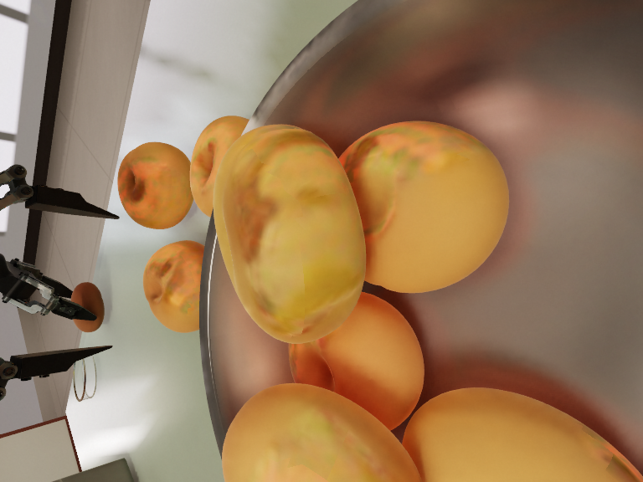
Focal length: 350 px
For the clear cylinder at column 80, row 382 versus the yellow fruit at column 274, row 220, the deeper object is the clear cylinder.
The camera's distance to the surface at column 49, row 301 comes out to 46.3 centimeters.
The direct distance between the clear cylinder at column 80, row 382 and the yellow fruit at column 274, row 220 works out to 69.8 centimeters.
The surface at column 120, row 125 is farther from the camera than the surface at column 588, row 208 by 147.4 centimeters.
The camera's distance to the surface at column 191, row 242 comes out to 33.9 centimeters.
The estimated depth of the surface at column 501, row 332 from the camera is 17.4 centimeters.
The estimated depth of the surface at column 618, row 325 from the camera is 14.5 centimeters.
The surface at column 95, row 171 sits 185.9 centimeters from the camera.
